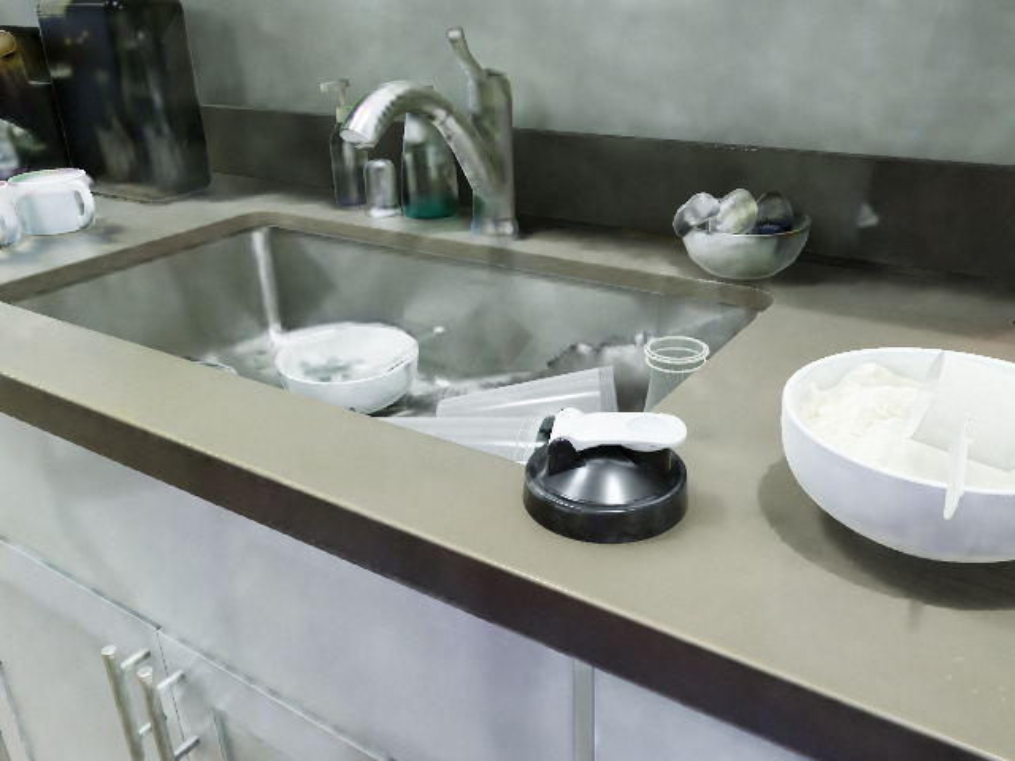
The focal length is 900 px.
Check whether the bottle lid at (x=646, y=482) measures more than 5 cm from side to side. Reply YES or NO.

YES

How far does the camera sit from the small bowl at (x=708, y=248), in centimeters?

86

For this photo, is the white scoop or the white mug at (x=40, y=198) closer to the camera?

white scoop

